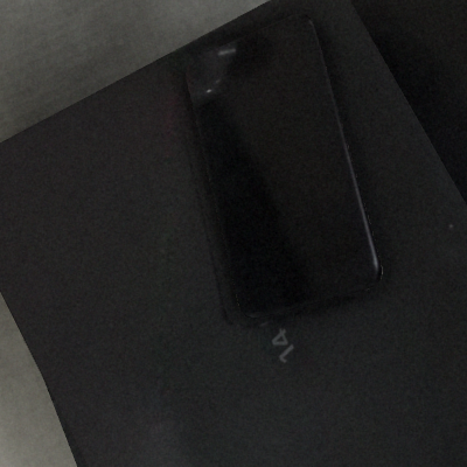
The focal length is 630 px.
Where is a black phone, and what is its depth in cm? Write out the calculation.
Pixel: (269, 204)
Edge pixels: (240, 37), (315, 303)
Size in the image = sqrt((315 - 240)^2 + (303 - 37)^2) = 276 px
Real size: about 15.0 cm
Depth = focal length * real size / size in the image = 630 * 15.0 / 276 = 34.2 cm
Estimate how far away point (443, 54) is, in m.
0.39
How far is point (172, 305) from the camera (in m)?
0.34
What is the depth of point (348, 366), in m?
0.32
